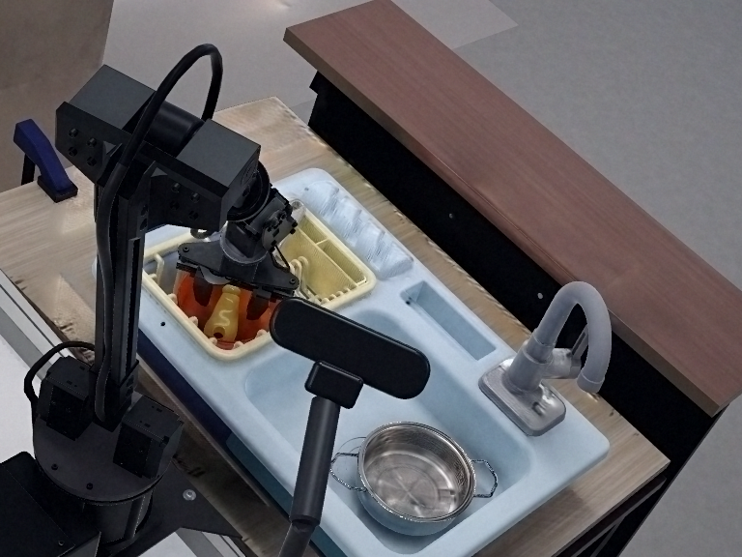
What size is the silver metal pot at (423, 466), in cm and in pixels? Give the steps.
Actual size ~ 9.9 cm
Opposite edges: (371, 432), (456, 515)
Size in pixels = sqrt((456 - 371)**2 + (515 - 432)**2) = 119 px
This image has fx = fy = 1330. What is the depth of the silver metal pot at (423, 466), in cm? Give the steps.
Depth = focal length * actual size / size in pixels = 1330 * 9.9 / 119 = 110.6 cm
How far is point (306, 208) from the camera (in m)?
1.219
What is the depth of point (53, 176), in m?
1.256
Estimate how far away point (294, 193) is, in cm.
123.9
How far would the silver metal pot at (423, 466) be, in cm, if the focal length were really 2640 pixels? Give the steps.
Depth = focal length * actual size / size in pixels = 2640 * 9.9 / 119 = 219.6 cm
